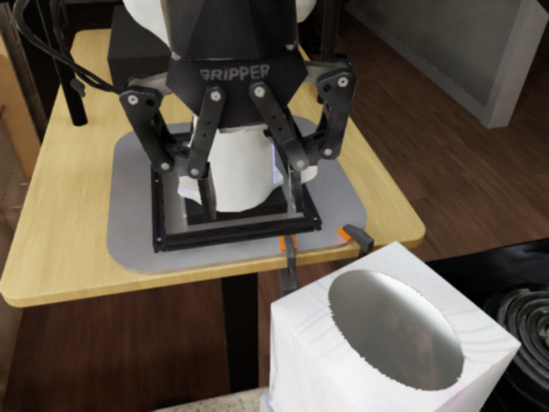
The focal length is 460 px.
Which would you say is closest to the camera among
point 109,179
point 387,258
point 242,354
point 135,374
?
point 387,258

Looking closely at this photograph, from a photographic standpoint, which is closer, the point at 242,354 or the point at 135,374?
the point at 242,354

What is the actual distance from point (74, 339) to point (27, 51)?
973 mm

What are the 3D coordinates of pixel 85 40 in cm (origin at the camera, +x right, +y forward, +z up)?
(-61.9, 150.0, 54.0)

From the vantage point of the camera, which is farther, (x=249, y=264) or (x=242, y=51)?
(x=249, y=264)

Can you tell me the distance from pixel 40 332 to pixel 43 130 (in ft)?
2.342

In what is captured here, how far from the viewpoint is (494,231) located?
2024 millimetres

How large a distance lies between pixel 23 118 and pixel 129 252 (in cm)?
108.6

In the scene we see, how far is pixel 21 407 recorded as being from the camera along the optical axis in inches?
54.18

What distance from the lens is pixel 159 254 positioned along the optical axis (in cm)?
76.2

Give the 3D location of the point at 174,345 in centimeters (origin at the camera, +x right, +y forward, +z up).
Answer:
(-33.8, 155.0, -47.1)

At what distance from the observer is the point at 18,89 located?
1.511 metres

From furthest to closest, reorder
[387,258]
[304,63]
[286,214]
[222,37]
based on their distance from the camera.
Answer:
[286,214]
[387,258]
[304,63]
[222,37]

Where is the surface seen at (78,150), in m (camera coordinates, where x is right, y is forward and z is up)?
(-0.431, 1.009, 0.122)

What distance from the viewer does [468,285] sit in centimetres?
58.1

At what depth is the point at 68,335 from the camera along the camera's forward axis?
1.574 metres

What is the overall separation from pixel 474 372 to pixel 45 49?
0.344m

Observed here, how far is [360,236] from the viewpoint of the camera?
76.5 centimetres

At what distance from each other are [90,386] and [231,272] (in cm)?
94.7

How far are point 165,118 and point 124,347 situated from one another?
839 millimetres

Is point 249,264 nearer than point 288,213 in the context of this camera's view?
Yes

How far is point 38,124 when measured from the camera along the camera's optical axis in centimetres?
164.2

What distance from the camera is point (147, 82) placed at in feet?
0.888
